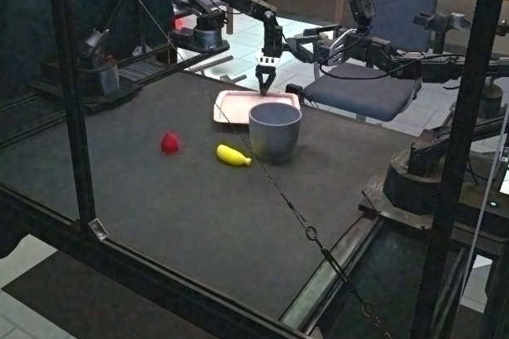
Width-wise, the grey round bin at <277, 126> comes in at 0.113 meters.
